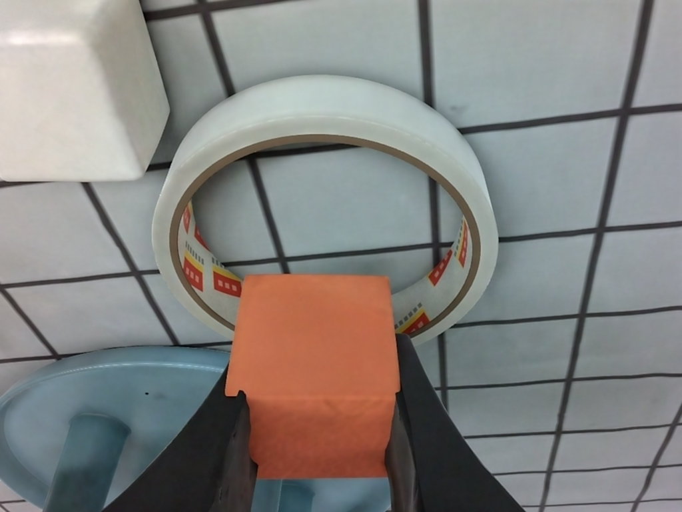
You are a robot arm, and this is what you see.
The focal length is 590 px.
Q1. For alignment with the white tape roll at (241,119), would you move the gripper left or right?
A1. The white tape roll? left.

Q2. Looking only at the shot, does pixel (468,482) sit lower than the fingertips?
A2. Yes.

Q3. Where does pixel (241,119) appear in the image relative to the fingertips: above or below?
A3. Pixel (241,119) appears above the fingertips in the image.

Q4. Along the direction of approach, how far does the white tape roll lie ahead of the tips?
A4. 22 mm along the approach axis.

